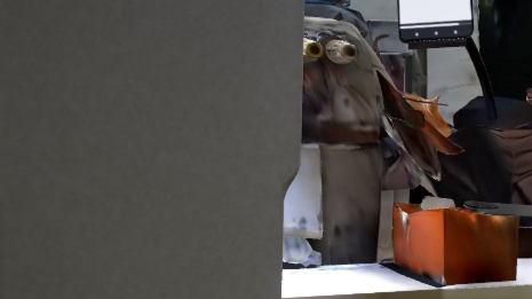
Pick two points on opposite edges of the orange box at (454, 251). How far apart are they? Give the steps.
True size ≈ 5.9 cm
Opposite edges: (453, 285), (456, 207)
Apparent size = √((456 − 453)² + (285 − 207)²) = 78 px
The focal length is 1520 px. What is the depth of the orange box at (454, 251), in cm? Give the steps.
Depth = focal length × true size ÷ apparent size = 1520 × 5.9 ÷ 78 = 115.0 cm
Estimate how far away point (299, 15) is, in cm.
84.6
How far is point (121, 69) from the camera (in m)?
0.810
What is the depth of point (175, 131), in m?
0.828
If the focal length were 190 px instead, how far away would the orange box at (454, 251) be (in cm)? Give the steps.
Depth = focal length × true size ÷ apparent size = 190 × 5.9 ÷ 78 = 14.4 cm
